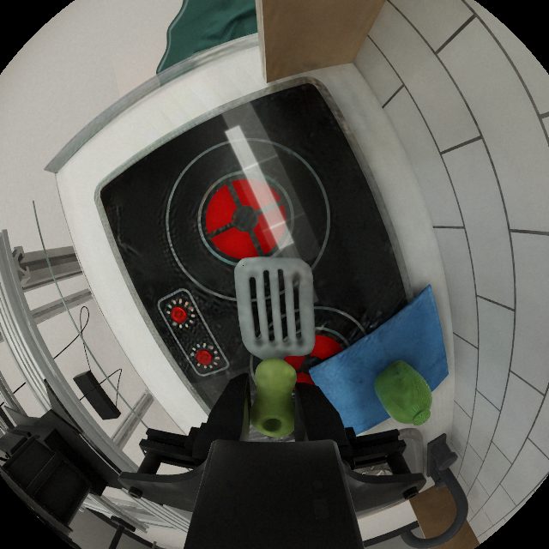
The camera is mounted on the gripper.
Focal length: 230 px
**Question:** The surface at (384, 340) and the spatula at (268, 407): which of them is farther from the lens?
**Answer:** The surface at (384, 340)

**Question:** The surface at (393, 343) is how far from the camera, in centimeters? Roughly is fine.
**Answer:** 15 cm

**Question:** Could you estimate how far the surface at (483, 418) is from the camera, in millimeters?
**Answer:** 124 mm

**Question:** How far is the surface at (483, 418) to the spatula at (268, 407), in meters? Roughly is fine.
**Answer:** 0.21 m

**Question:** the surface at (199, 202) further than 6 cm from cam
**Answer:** Yes

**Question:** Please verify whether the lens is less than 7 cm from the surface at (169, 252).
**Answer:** No

